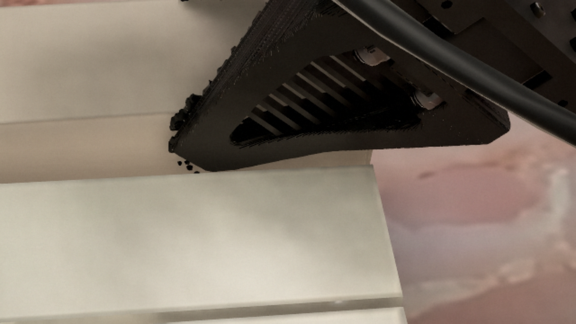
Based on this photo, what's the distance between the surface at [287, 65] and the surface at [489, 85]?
86 millimeters
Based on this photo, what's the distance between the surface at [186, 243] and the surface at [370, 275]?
43 millimeters
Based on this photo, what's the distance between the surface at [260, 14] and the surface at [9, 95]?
69 millimeters
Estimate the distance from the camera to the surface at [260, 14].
367 millimeters
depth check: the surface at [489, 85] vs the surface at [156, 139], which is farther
the surface at [156, 139]
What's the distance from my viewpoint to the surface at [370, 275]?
365 millimeters
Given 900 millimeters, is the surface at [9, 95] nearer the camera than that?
yes
